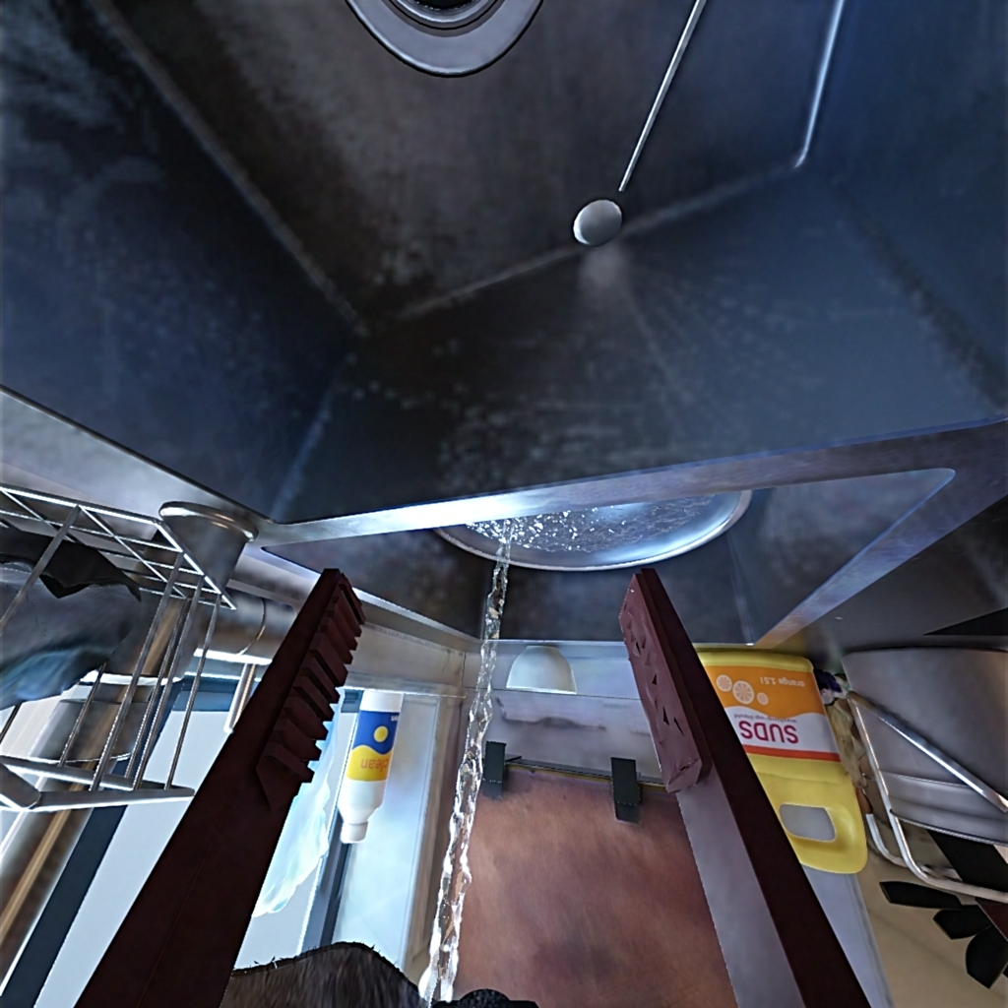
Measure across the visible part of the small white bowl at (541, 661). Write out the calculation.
Actual size: about 9.5 cm
Edges: (512, 665), (572, 671)
Size in the image = sqrt((572 - 512)^2 + (671 - 665)^2) = 60 px
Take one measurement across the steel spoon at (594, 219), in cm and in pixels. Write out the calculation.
Actual size: about 2.6 cm
Edges: (583, 208), (612, 238)
Size in the image = sqrt((612 - 583)^2 + (238 - 208)^2) = 42 px
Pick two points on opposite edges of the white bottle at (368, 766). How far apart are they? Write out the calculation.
Actual size: about 6.4 cm
Edges: (347, 761), (388, 771)
Size in the image = sqrt((388 - 347)^2 + (771 - 761)^2) = 42 px
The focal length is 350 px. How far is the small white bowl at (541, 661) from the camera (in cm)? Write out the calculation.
Distance = focal length * actual size / size in the image = 350 * 9.5 / 60 = 55.4 cm
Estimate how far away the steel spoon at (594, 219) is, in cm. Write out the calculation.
Distance = focal length * actual size / size in the image = 350 * 2.6 / 42 = 21.7 cm
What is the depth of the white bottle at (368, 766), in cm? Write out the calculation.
Distance = focal length * actual size / size in the image = 350 * 6.4 / 42 = 53.3 cm
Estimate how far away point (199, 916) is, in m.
0.052
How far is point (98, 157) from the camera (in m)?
0.162
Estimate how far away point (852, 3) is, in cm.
14.9
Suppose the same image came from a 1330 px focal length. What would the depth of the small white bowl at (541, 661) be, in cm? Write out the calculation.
Distance = focal length * actual size / size in the image = 1330 * 9.5 / 60 = 210.6 cm
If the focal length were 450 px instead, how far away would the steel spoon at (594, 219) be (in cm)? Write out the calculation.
Distance = focal length * actual size / size in the image = 450 * 2.6 / 42 = 27.9 cm
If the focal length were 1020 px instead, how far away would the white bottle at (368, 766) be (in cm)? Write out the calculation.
Distance = focal length * actual size / size in the image = 1020 * 6.4 / 42 = 155.4 cm
